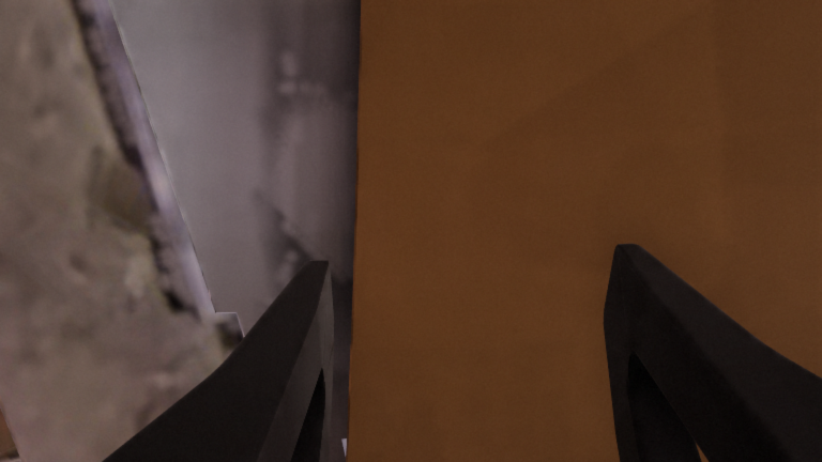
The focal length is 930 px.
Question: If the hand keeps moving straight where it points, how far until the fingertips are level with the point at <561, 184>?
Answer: About 4.3 cm

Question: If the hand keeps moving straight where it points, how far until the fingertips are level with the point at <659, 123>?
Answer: About 4.8 cm

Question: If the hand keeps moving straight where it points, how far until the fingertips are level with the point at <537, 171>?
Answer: About 4.4 cm

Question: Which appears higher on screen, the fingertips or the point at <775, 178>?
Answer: The point at <775, 178>

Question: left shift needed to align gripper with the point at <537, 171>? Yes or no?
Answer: No

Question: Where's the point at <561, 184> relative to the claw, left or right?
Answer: Right

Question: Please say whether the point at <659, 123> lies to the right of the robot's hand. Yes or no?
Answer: Yes

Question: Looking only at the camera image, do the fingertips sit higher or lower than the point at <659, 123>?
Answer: Lower

